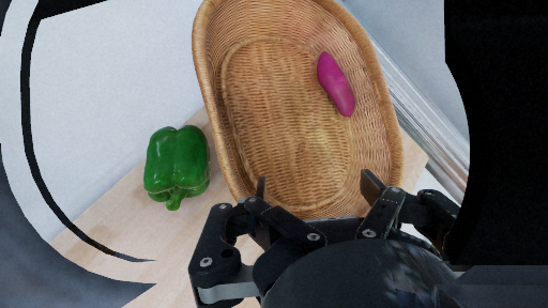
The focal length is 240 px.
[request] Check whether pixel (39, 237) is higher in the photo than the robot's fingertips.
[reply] No.
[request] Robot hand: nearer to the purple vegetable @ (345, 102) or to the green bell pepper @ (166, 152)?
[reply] The green bell pepper.
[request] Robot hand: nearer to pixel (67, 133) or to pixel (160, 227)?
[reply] Pixel (160, 227).
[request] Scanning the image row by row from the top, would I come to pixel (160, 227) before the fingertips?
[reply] No.
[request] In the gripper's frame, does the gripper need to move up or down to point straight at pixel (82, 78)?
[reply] Up.
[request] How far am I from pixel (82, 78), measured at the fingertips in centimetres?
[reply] Approx. 30.9 centimetres.
